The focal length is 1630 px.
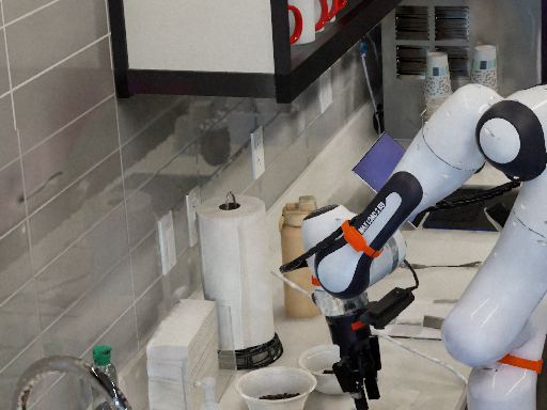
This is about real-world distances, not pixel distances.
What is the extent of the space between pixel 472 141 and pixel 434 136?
0.06 m

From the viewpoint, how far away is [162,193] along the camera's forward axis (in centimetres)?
321.6

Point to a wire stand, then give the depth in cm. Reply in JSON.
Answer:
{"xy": [250, 353], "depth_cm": 326.2}

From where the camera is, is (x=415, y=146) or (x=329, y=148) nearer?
(x=415, y=146)

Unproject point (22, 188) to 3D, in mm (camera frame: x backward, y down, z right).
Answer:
(-2614, -27, -402)

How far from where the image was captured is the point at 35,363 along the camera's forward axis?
7.997 ft

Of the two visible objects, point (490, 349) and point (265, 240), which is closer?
point (490, 349)

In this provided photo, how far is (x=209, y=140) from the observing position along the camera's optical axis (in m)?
3.47

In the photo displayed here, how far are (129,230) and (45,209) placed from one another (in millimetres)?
377

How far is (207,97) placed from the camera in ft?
11.32

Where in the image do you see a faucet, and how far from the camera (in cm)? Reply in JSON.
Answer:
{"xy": [104, 388], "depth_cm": 237.6}

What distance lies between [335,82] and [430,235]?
0.67m

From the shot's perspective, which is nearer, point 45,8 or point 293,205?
point 45,8

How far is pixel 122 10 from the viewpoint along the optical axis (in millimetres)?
2912

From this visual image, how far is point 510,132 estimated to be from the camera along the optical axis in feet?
7.74

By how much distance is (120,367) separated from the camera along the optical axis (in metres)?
3.04

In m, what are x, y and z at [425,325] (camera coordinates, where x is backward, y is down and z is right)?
(-3.412, 0.252, 0.319)

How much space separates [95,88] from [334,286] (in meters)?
0.60

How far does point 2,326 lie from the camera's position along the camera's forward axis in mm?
2562
